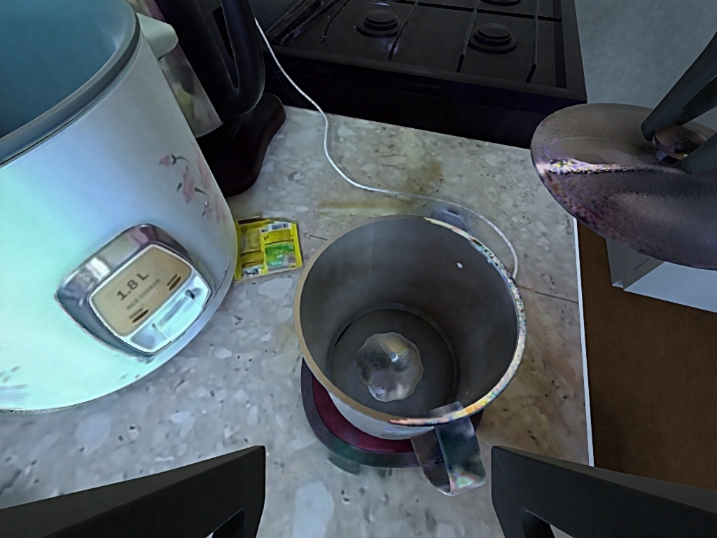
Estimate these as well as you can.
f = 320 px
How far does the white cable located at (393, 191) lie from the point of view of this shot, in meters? Approximately 0.381 meters
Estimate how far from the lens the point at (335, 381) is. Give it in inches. Approximately 10.3 inches
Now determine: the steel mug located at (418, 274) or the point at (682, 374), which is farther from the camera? The point at (682, 374)
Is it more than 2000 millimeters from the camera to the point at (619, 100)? No
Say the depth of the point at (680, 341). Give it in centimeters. Approximately 126.4 centimeters
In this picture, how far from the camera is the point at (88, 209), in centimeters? Approximately 15.3 centimeters
